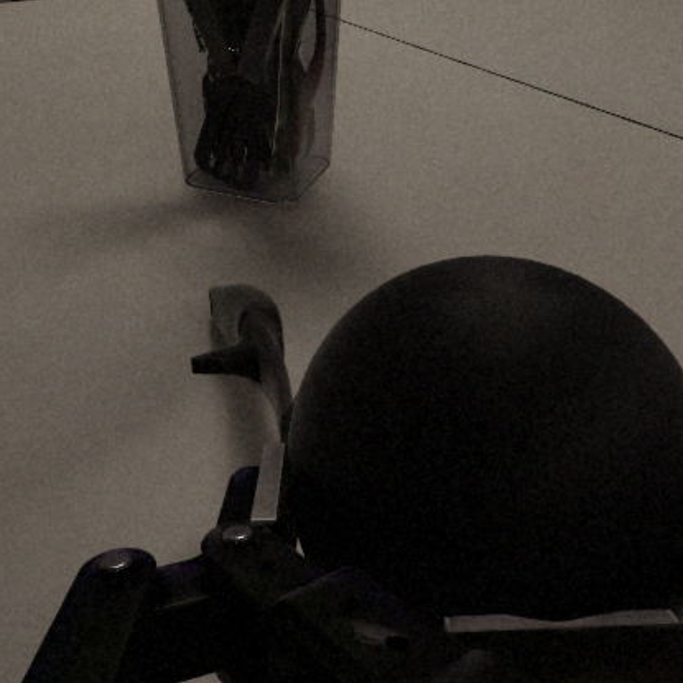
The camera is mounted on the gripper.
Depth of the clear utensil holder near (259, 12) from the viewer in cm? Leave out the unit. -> 42.8
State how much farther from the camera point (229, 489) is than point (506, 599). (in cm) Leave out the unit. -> 3.5
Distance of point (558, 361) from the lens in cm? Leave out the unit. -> 10.9
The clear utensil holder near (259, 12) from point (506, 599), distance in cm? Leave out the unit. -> 41.2
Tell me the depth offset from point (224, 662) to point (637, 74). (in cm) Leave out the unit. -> 70.8
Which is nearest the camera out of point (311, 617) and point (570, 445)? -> point (311, 617)
